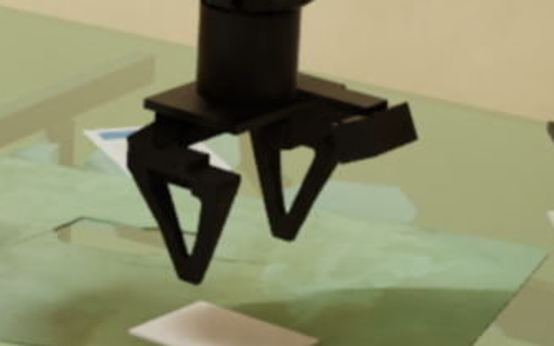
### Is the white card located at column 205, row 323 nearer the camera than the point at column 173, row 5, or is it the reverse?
white card located at column 205, row 323

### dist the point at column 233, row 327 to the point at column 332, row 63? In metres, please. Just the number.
0.55

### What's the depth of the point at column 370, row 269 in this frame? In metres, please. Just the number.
1.98

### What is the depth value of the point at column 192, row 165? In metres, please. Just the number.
1.78

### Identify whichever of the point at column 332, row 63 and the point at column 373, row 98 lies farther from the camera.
point at column 332, row 63

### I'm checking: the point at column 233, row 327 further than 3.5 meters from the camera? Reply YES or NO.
NO

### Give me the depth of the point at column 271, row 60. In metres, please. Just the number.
1.80

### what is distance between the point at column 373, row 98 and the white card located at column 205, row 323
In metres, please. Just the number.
0.18

